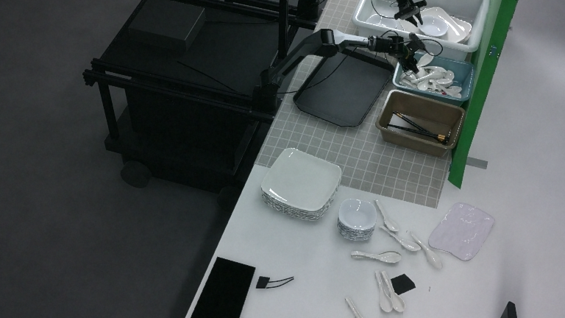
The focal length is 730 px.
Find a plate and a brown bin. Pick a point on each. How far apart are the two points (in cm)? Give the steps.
Plate: pixel (304, 189), depth: about 249.4 cm
Brown bin: pixel (445, 112), depth: about 275.5 cm
Gap across the image: about 60.7 cm
Depth gap = 275.5 - 249.4 = 26.1 cm
Distance = sqrt(gap across the image^2 + depth gap^2) = sqrt(60.7^2 + 26.1^2) = 66.1 cm
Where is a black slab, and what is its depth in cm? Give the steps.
Position in the image: (216, 291)
Edges: (204, 286), (245, 299)
Span in pixels = sqrt((245 - 204)^2 + (299 - 286)^2) = 43 px
True span: about 13.9 cm
Depth = focal length * true span / span in pixels = 730 * 13.9 / 43 = 236.0 cm
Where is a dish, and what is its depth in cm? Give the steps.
Position in the image: (361, 219)
Edges: (339, 210), (376, 219)
Span in pixels = sqrt((376 - 339)^2 + (219 - 210)^2) = 38 px
True span: about 12.6 cm
Depth = focal length * true span / span in pixels = 730 * 12.6 / 38 = 242.1 cm
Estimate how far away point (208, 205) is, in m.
3.456
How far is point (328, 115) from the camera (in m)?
2.808
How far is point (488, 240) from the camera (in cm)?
245.2
